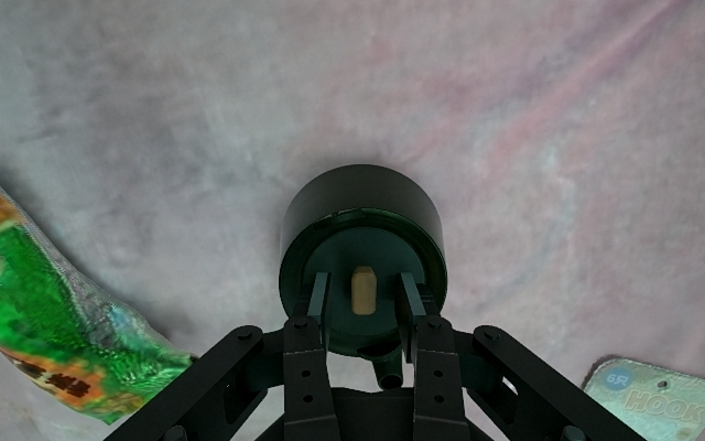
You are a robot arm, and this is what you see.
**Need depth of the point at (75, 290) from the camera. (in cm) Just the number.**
20.9

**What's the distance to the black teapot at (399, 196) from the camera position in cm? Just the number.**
18.3

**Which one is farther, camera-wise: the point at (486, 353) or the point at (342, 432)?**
point at (486, 353)

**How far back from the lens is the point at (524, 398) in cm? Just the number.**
10.8

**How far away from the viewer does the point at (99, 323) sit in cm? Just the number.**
21.3

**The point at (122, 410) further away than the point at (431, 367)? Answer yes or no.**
Yes.

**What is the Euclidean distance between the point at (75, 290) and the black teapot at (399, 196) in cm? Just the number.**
18.5

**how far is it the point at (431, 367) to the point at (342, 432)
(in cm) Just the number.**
3.0

